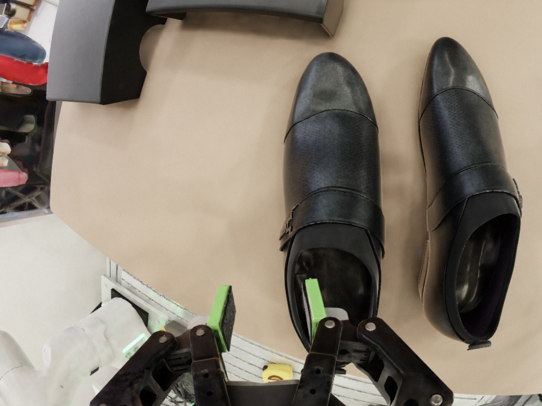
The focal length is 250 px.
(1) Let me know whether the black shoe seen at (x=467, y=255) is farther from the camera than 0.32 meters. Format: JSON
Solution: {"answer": false}
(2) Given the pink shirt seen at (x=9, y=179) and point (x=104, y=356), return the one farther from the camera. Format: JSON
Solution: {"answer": "pink shirt seen at (x=9, y=179)"}
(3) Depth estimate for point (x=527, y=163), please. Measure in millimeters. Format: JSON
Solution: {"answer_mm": 168}
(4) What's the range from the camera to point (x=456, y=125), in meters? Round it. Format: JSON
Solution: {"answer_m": 0.15}
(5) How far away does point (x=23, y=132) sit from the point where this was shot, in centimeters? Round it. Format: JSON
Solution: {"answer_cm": 76}
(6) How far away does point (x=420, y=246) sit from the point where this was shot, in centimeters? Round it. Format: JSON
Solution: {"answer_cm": 22}
